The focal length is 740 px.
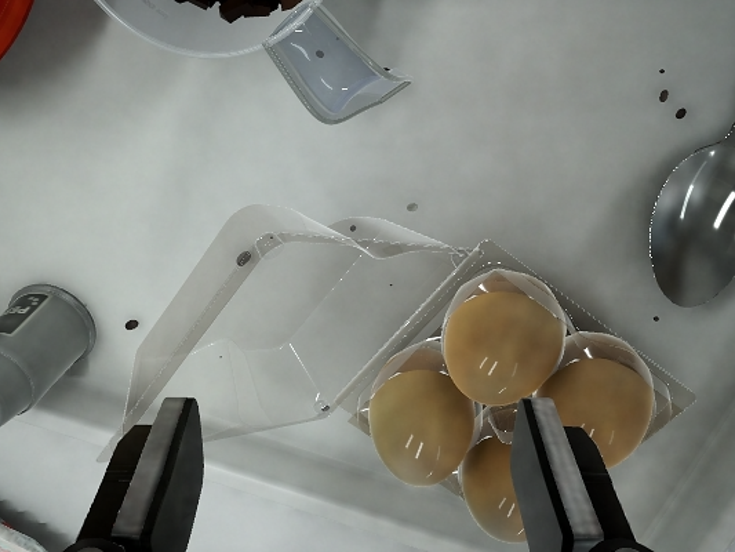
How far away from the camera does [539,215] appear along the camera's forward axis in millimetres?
310

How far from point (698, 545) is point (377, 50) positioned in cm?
26.5

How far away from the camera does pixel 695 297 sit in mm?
290

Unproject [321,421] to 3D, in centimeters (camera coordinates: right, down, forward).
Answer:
(-2.3, 7.4, 37.7)

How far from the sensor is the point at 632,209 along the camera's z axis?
0.994 ft

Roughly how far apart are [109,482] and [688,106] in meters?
0.24

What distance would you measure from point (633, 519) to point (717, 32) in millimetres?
236

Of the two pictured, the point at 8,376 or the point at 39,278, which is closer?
the point at 8,376

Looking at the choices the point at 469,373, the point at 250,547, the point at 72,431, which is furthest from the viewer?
the point at 250,547

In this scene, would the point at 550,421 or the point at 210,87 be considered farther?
the point at 210,87

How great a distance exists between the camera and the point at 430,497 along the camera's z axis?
0.38 meters

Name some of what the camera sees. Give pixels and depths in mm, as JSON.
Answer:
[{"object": "egg carton", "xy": [287, 300], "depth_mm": 281}, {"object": "red handled spoon", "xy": [684, 262], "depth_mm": 294}]

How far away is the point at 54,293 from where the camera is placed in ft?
1.18

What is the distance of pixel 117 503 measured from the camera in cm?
12.8

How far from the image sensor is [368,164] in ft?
1.02

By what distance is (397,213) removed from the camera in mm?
318

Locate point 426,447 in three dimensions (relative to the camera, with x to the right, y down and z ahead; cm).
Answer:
(2.3, 6.7, 29.1)

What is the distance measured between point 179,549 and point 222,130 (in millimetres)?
208
